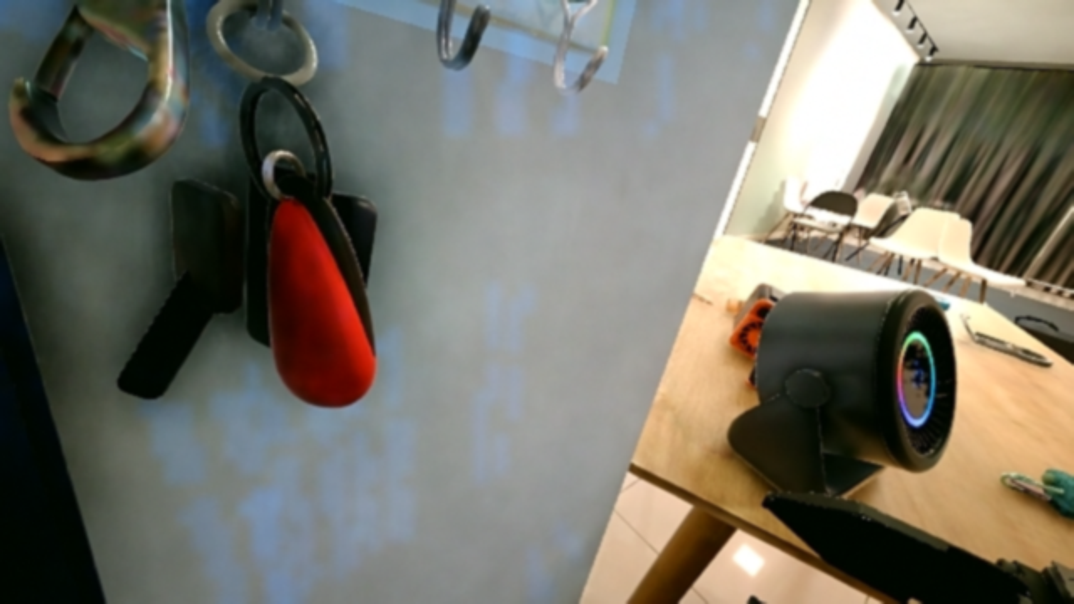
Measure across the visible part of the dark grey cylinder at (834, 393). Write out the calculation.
Physical size ≈ 16.4 cm
Opposite edges: (758, 396), (956, 390)
Size in pixels = √((956 - 758)² + (396 - 390)²) = 198 px
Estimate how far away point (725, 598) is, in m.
1.061
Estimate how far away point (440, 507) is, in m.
0.218
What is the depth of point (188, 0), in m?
0.087
